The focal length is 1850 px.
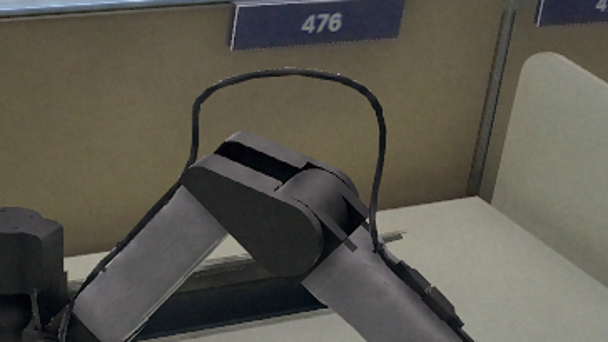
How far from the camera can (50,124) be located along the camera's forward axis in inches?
74.72

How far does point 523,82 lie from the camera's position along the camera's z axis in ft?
7.11

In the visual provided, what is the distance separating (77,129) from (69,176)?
53 mm

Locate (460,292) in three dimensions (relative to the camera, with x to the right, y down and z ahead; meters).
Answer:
(0.168, 0.131, 2.005)

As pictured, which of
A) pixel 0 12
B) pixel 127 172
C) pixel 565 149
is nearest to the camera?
pixel 0 12

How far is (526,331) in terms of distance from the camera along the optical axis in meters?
1.95

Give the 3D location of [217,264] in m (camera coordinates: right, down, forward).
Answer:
(-0.089, 0.096, 1.906)

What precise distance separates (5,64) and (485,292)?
575 mm

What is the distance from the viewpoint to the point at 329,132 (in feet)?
6.93

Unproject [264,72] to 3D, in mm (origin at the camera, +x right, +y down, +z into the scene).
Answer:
(-29, -74, 1392)

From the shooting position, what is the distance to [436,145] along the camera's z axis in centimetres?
221.3

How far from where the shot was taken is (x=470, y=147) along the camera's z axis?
224.5 cm

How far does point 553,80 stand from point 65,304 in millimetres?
733

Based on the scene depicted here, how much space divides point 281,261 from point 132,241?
0.512ft

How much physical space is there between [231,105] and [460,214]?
1.099 feet

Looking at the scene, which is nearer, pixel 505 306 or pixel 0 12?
pixel 0 12

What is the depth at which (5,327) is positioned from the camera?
1.60 m

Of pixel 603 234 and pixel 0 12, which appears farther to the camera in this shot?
pixel 603 234

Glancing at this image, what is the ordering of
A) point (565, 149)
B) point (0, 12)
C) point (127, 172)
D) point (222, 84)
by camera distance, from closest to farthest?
1. point (222, 84)
2. point (0, 12)
3. point (127, 172)
4. point (565, 149)

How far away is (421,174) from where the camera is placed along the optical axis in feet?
7.28

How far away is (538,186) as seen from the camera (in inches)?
85.48

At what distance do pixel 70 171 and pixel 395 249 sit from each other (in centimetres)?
38.4
